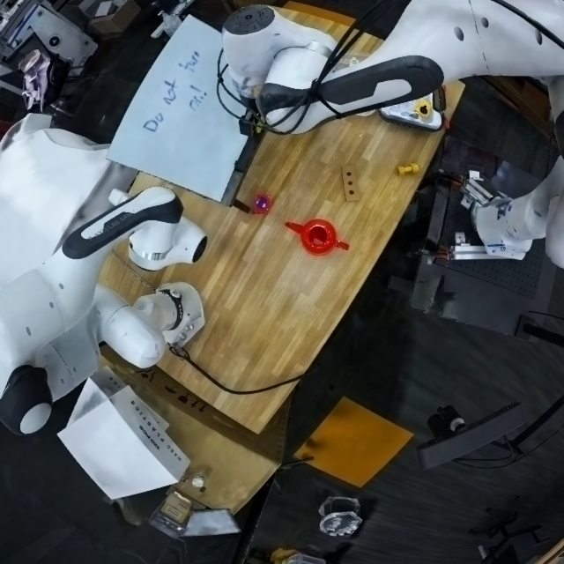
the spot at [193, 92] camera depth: 50cm.
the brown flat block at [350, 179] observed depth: 78cm.
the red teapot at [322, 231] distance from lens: 82cm.
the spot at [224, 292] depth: 88cm.
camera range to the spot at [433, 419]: 39cm.
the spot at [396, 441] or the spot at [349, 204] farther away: The spot at [396, 441].
